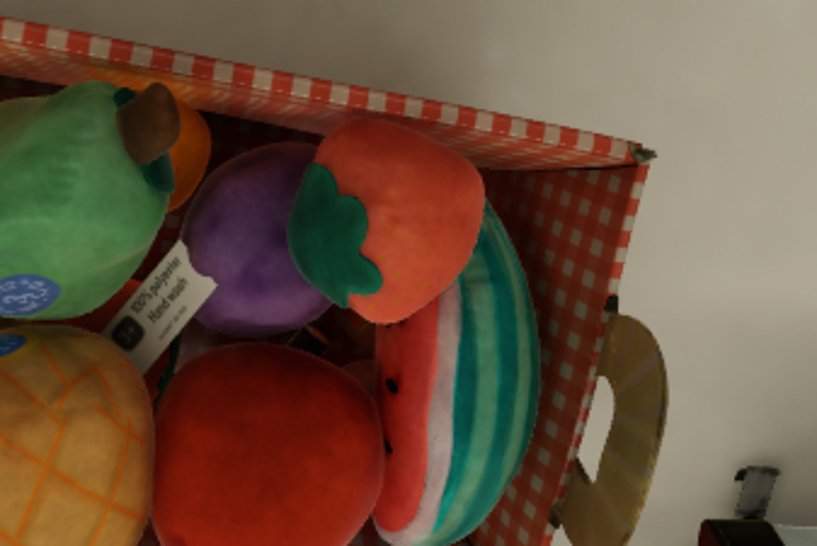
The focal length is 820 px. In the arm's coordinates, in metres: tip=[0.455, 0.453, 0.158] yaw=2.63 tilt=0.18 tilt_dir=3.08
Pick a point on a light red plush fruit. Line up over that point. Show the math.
Light red plush fruit: pixel (427, 200)
Going straight down, the gripper lands at: (266, 214)
Offset right in the image ~ 0.041 m
Offset up in the image ~ 0.014 m
Image right, in the arm's axes = (cos(yaw), sin(yaw)) = (cos(2.63), sin(2.63)) = (-0.872, 0.490)
Image up, in the arm's axes = (-sin(yaw), cos(yaw)) = (-0.490, -0.872)
Move = offset right * image right + offset up * image up = 0.041 * (-0.872, 0.490) + 0.014 * (-0.490, -0.872) = (-0.043, 0.008) m
New position = tip + move = (0.455, 0.453) + (-0.043, 0.008) = (0.412, 0.461) m
Distance to move = sqrt((-0.043)**2 + 0.008**2) = 0.044 m
Lined up before the move (within 0.02 m)? 0.044 >= 0.02, so no
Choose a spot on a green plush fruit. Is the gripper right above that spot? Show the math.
Green plush fruit: pixel (30, 163)
Going straight down, the gripper lands at: (266, 214)
Offset right in the image ~ -0.058 m
Offset up in the image ~ 0.025 m
Image right, in the arm's axes = (cos(yaw), sin(yaw)) = (cos(2.63), sin(2.63)) = (-0.872, 0.490)
Image up, in the arm's axes = (-sin(yaw), cos(yaw)) = (-0.490, -0.872)
Move = offset right * image right + offset up * image up = -0.058 * (-0.872, 0.490) + 0.025 * (-0.490, -0.872) = (0.038, -0.050) m
New position = tip + move = (0.455, 0.453) + (0.038, -0.050) = (0.493, 0.403) m
Distance to move = sqrt(0.038**2 + (-0.050)**2) = 0.063 m
Lined up (within 0.02 m)? 0.063 >= 0.02, so no
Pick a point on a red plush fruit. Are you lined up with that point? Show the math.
Red plush fruit: pixel (246, 462)
Going straight down, the gripper lands at: (266, 214)
Offset right in the image ~ -0.009 m
Offset up in the image ~ -0.064 m
Image right, in the arm's axes = (cos(yaw), sin(yaw)) = (cos(2.63), sin(2.63)) = (-0.872, 0.490)
Image up, in the arm's axes = (-sin(yaw), cos(yaw)) = (-0.490, -0.872)
Move = offset right * image right + offset up * image up = -0.009 * (-0.872, 0.490) + (-0.064) * (-0.490, -0.872) = (0.039, 0.051) m
New position = tip + move = (0.455, 0.453) + (0.039, 0.051) = (0.494, 0.504) m
Distance to move = sqrt(0.039**2 + 0.051**2) = 0.064 m
Lined up (within 0.02 m)? 0.064 >= 0.02, so no
